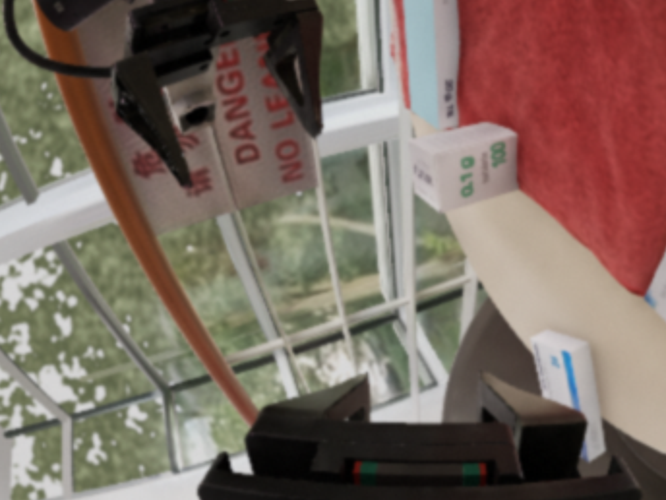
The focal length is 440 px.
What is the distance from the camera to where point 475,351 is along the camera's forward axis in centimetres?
90.7

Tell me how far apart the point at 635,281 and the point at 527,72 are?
0.482ft

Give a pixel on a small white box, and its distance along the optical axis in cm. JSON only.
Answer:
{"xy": [457, 171], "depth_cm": 27.5}

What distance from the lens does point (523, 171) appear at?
272 mm

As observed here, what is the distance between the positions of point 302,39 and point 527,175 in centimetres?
16.8

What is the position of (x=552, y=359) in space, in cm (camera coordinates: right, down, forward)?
(17.2, 8.9, 31.5)

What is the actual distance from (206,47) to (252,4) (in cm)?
4.6

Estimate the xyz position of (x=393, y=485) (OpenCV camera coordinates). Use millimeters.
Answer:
(11, 52, 89)

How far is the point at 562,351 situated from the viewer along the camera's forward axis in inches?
11.72

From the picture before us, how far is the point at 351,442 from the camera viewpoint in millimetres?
99

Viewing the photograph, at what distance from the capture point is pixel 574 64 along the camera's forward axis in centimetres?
20.4

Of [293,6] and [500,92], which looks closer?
[293,6]

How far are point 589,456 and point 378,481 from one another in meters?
0.310

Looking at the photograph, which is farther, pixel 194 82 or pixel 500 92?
pixel 194 82

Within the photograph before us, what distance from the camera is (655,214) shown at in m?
0.182

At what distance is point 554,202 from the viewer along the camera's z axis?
248mm

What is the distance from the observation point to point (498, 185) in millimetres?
288

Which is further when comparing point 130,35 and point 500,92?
point 500,92
